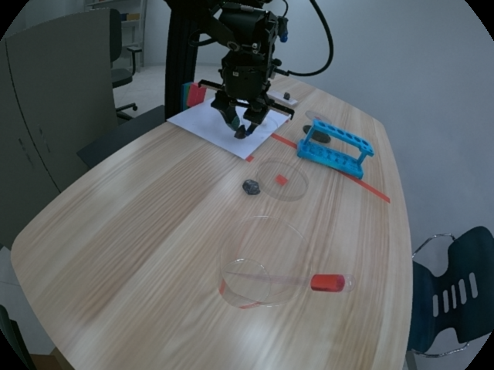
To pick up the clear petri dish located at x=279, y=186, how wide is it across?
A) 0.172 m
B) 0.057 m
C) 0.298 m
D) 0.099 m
D) 0.099 m
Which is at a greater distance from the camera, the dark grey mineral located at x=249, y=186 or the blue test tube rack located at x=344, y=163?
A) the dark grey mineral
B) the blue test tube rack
B) the blue test tube rack
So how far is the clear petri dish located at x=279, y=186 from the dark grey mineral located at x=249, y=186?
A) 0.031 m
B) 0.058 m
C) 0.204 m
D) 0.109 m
B) 0.058 m
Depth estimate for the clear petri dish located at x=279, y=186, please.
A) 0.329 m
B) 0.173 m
A) 0.329 m
